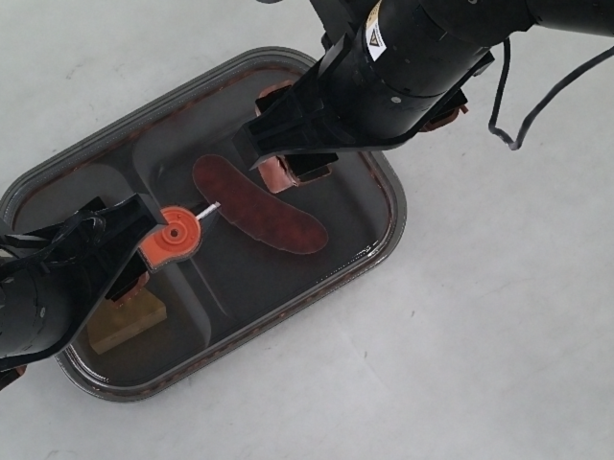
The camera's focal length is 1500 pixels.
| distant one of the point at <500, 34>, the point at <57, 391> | point at <57, 391> |
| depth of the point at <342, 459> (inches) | 35.5 |
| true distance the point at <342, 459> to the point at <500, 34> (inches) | 12.8 |
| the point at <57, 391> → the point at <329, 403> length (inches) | 6.5 |
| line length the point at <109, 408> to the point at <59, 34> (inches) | 9.9 |
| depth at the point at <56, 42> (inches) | 38.6 |
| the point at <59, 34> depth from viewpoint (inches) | 38.7 |
